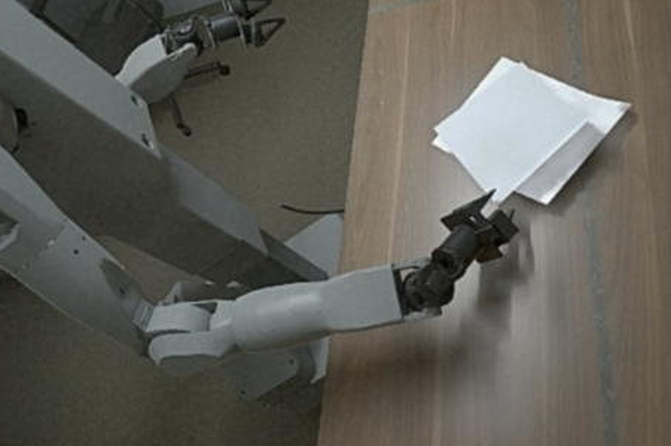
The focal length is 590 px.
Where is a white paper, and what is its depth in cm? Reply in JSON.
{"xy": [524, 133], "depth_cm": 110.2}
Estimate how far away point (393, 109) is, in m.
1.27
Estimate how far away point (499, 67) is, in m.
1.19
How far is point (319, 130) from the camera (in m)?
2.54
